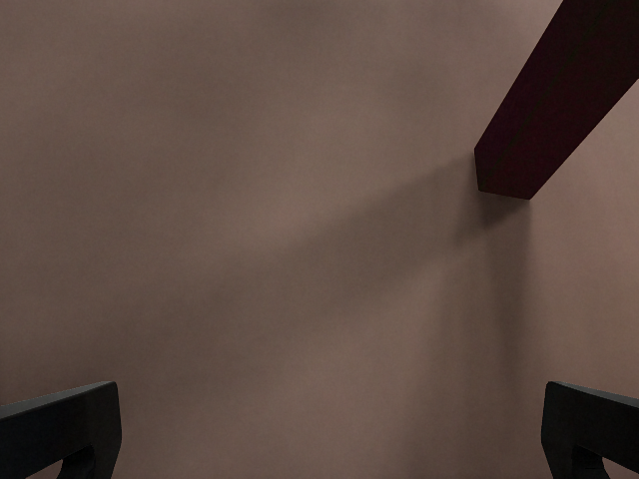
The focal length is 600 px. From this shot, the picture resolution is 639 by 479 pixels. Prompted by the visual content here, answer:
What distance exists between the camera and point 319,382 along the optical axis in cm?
24.3

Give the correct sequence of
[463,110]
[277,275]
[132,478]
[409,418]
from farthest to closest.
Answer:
[463,110], [277,275], [409,418], [132,478]

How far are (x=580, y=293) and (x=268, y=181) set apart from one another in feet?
0.531

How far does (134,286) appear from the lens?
0.817 feet

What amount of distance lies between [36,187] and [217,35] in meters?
0.136

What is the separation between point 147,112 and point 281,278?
111mm

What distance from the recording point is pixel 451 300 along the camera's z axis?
0.277m

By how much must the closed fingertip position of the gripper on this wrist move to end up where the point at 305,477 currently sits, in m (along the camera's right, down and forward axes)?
(-0.008, 0.052, 0.097)

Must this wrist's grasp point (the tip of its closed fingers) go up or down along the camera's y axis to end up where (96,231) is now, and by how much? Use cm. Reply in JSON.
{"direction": "up", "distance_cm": 3.9}

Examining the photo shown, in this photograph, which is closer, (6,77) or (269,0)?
(6,77)

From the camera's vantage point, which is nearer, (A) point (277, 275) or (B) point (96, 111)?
(A) point (277, 275)

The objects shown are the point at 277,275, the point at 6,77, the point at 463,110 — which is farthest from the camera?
the point at 463,110

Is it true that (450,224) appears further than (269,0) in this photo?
No

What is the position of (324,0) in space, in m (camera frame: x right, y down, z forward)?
(0.003, -0.149, 0.376)

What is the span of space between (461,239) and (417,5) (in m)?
0.180

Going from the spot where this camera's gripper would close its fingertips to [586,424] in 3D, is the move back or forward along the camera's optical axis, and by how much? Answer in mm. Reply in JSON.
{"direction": "back", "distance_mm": 21}

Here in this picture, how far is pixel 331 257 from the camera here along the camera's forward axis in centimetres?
27.6

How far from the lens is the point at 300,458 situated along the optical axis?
8.90 inches

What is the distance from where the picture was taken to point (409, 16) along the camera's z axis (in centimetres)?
38.5

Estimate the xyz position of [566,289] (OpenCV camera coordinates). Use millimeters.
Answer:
(120, 25, 294)

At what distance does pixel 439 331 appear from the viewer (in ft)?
0.876

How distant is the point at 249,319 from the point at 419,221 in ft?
0.331

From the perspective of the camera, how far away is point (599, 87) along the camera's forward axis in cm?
25.1

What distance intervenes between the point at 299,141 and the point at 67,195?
114mm

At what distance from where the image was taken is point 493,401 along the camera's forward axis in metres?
0.254

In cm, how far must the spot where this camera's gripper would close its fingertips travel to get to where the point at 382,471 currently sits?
11.8

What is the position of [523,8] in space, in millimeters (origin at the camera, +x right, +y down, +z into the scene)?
(141, -159, 416)
